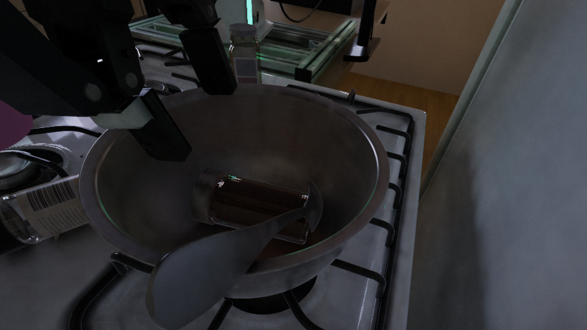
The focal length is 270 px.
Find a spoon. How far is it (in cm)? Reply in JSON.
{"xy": [173, 276], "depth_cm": 7.2}
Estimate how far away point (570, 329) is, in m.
0.167
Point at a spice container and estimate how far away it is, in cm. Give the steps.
Pixel: (59, 207)
Edge pixels: (36, 186), (51, 237)
Size in pixels = sqrt((51 - 36)^2 + (237 - 186)^2) = 53 px
Real size: about 4.4 cm
Depth = focal length * real size / size in pixels = 270 * 4.4 / 53 = 22.4 cm
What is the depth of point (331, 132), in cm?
23.2
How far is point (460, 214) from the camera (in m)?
0.414
